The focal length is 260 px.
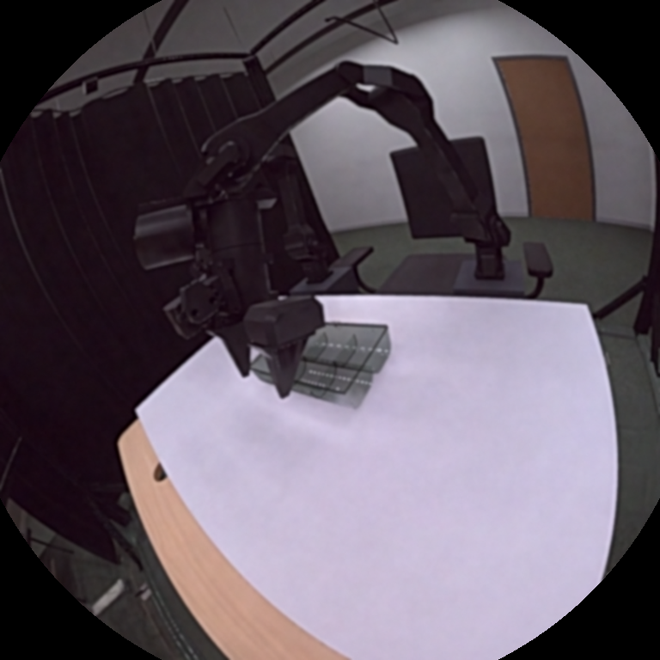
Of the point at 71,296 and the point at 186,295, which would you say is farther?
the point at 71,296

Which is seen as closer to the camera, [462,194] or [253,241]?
[253,241]

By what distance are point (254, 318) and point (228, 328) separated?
127 mm

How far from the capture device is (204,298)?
0.620ft

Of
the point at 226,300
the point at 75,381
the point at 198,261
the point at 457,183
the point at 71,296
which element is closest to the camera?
the point at 226,300

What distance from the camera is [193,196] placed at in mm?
182

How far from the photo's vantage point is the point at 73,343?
2.419ft

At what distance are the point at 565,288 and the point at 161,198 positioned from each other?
100.21 inches

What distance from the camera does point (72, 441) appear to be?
0.75 metres

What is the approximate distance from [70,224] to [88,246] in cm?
16.8

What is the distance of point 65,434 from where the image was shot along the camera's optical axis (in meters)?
0.72

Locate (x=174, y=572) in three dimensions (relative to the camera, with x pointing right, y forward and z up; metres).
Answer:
(-0.188, 0.164, -0.293)

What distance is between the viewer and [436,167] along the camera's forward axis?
0.31m

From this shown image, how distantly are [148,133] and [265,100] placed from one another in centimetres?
74.6

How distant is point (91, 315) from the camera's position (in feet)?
2.62

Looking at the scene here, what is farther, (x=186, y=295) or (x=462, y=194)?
(x=462, y=194)

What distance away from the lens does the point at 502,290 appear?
1.245 feet

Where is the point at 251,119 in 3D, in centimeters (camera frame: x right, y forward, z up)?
(-7.7, 18.1, 20.6)

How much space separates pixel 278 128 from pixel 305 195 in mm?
1429

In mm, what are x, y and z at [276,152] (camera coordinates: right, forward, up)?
(-133, 517, 440)

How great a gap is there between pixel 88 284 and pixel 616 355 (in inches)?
99.26

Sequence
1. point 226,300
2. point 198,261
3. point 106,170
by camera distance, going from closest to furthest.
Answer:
point 226,300 → point 198,261 → point 106,170

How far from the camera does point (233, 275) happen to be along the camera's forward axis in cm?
22.5
